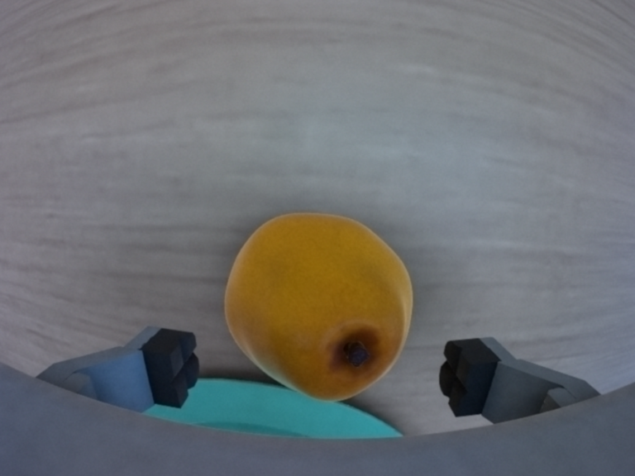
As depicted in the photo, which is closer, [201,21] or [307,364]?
[307,364]

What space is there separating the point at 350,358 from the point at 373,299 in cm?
1.6

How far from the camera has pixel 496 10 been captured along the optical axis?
12.9 cm

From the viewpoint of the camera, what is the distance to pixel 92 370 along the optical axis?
0.06 meters

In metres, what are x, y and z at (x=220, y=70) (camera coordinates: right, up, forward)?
(-0.048, 0.082, 0.137)

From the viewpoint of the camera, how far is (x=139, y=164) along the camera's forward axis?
5.67 inches

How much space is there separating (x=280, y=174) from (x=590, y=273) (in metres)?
0.20

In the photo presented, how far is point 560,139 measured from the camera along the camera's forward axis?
5.53 inches

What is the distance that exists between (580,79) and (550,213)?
0.09 meters

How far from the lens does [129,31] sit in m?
0.13

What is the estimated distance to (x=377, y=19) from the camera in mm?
132

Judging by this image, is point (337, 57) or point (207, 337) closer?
point (337, 57)

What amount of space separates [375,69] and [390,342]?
12.3 centimetres

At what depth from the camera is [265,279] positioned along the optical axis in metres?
0.09

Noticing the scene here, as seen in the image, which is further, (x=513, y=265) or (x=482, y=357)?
(x=513, y=265)

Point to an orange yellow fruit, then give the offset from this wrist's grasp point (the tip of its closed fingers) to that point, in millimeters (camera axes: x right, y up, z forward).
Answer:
(325, 296), offset (1, 22, -12)

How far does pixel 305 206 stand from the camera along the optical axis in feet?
0.48

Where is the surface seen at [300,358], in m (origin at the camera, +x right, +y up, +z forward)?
(-0.004, -0.029, 0.074)
